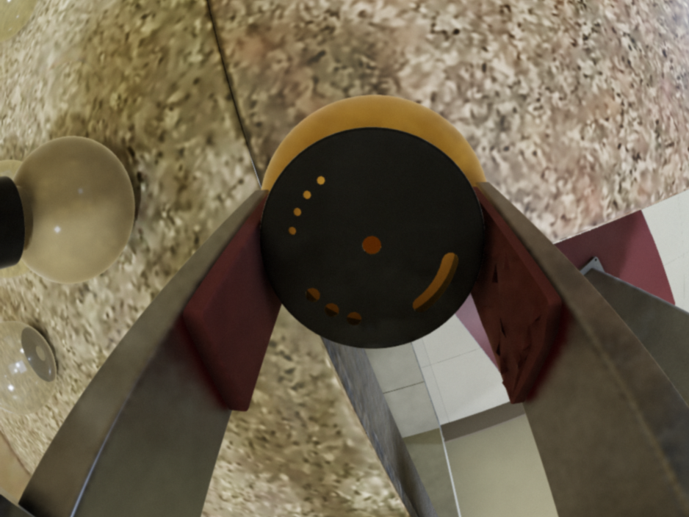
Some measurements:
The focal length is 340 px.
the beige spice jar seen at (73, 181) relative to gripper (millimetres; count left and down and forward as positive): 137, -8, 41
